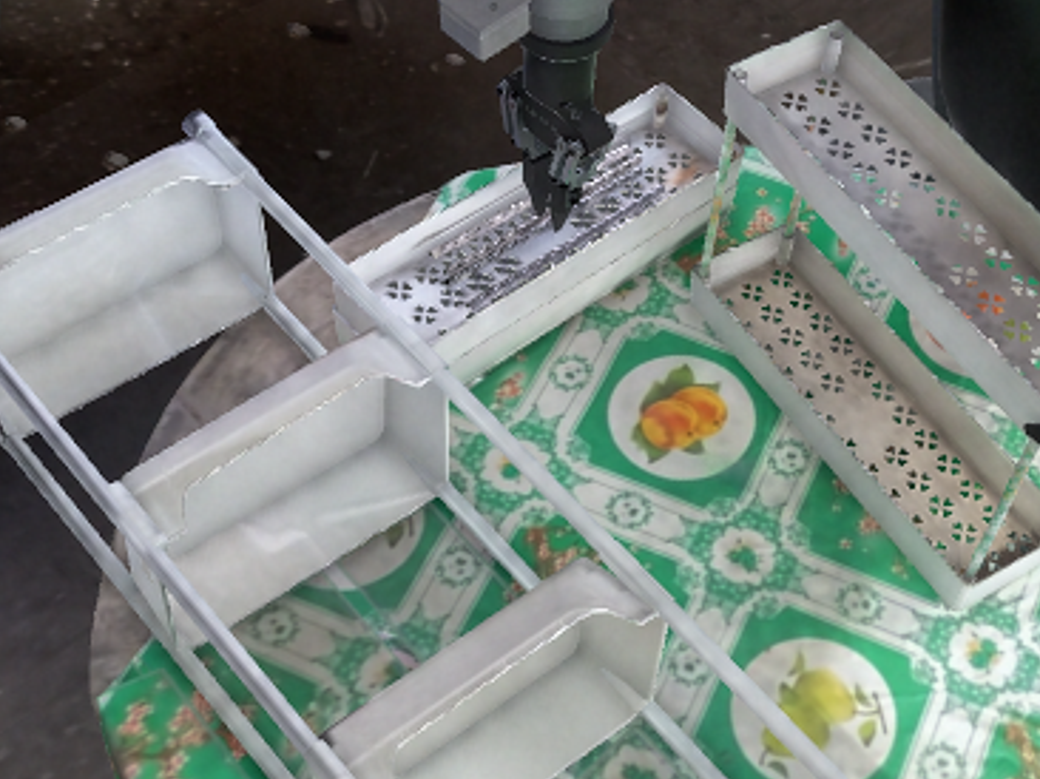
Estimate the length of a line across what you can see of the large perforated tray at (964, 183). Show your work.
Actual size ≈ 10.8 cm
Opposite edges: (882, 281), (994, 169)
Size in pixels = sqrt((994 - 882)^2 + (281 - 169)^2) = 158 px
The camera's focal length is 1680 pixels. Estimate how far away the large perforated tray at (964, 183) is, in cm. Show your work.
Distance = focal length * actual size / size in pixels = 1680 * 10.8 / 158 = 114.8 cm
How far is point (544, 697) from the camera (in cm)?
112.7
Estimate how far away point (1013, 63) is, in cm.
138.1
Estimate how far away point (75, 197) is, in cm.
118.2
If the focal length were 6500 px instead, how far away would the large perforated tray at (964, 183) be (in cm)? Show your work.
Distance = focal length * actual size / size in pixels = 6500 * 10.8 / 158 = 444.3 cm
